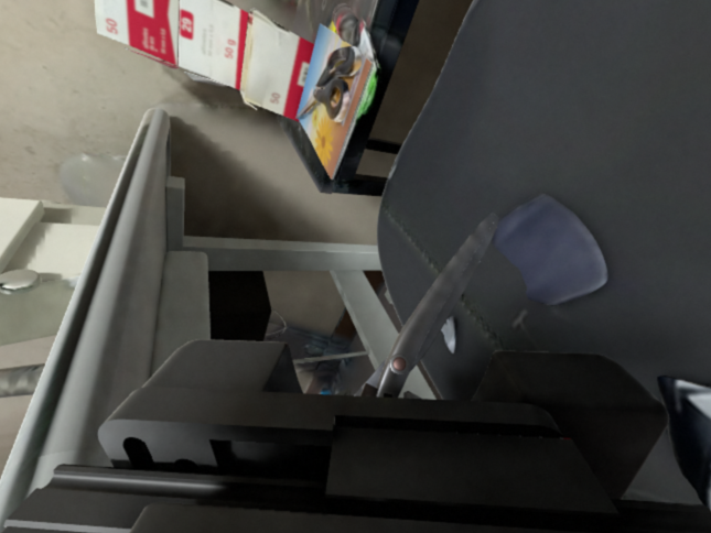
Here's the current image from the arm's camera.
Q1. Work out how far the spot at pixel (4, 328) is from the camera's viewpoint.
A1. around 37.5 centimeters

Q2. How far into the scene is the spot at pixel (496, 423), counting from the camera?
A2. around 3.5 centimeters

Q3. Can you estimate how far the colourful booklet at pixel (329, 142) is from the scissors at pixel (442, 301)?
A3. around 27.5 centimeters

